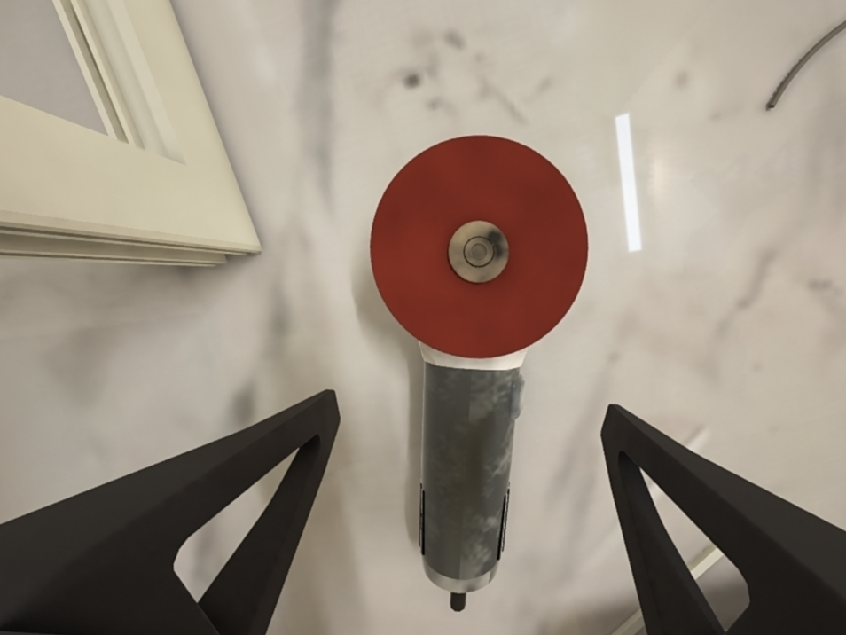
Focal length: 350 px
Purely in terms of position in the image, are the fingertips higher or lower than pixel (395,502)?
Higher
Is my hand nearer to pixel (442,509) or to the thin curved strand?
Pixel (442,509)
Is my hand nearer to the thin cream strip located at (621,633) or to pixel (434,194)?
Pixel (434,194)
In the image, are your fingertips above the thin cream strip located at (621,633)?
Yes
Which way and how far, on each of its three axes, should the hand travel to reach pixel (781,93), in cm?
Right 19.3 cm, up 10.5 cm, forward 18.6 cm
